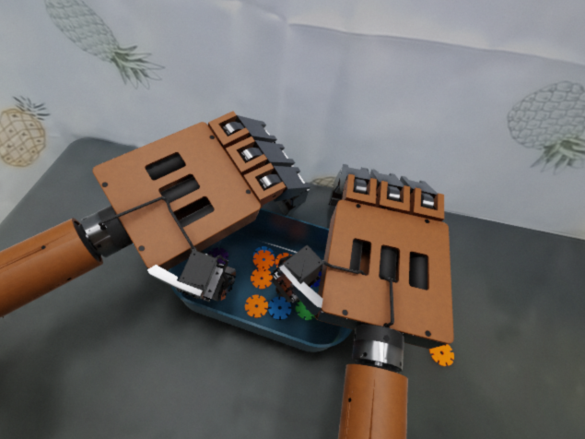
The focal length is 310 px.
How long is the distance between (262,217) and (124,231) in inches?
8.21

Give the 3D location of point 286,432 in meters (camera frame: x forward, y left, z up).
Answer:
(0.343, 0.009, -0.242)

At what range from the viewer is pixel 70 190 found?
1.598ft

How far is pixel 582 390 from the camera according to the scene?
41.9cm

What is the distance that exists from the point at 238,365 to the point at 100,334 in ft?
0.592

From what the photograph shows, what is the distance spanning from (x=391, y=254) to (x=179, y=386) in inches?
11.35

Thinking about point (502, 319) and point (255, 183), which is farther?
point (502, 319)

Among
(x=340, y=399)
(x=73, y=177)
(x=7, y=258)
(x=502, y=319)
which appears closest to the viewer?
(x=7, y=258)

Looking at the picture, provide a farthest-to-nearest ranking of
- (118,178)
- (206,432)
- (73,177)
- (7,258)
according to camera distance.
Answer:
(73,177), (206,432), (118,178), (7,258)

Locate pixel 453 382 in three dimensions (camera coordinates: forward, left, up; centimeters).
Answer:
(40.1, -20.1, -20.8)

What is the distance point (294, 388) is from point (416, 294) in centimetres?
19.5

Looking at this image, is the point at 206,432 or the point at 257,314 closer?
the point at 206,432

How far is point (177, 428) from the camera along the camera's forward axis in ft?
1.079

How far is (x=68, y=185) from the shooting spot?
0.492 metres

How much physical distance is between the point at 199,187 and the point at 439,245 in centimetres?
25.0

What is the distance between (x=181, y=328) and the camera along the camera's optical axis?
1.277 ft

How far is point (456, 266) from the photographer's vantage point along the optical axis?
1.650 ft

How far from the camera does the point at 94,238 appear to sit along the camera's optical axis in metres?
0.259

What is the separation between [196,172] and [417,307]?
24.6cm

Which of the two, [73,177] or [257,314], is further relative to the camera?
[73,177]

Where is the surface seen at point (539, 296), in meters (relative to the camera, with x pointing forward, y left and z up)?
(0.491, -0.370, -0.118)

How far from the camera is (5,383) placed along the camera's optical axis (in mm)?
327

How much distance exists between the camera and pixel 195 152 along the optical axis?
312 millimetres
